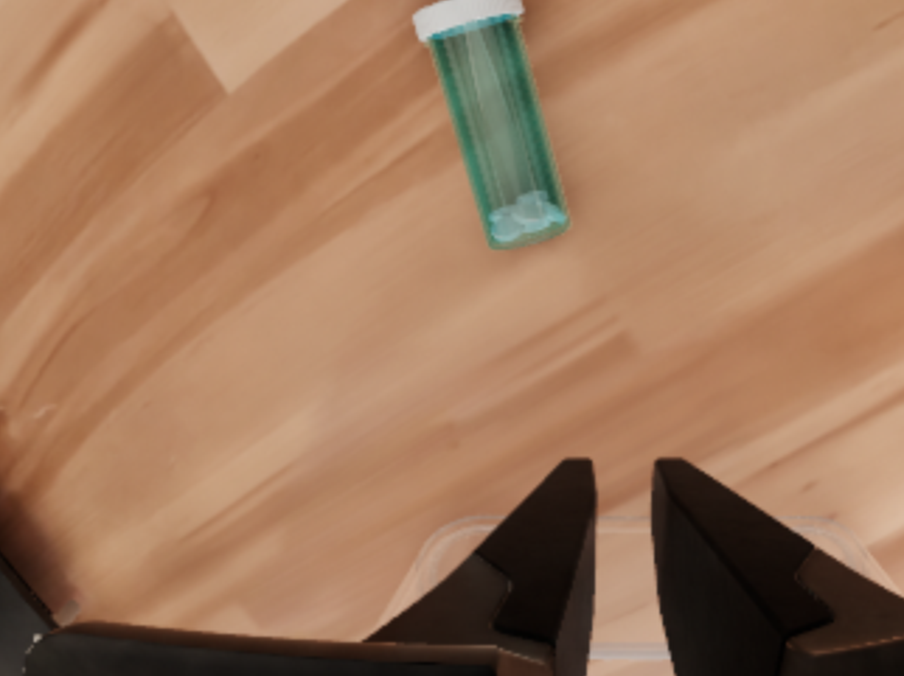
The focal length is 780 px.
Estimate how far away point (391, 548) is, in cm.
24.8
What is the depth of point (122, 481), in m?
0.25
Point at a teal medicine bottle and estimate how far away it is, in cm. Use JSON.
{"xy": [515, 206], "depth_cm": 18.1}
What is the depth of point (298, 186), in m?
0.20
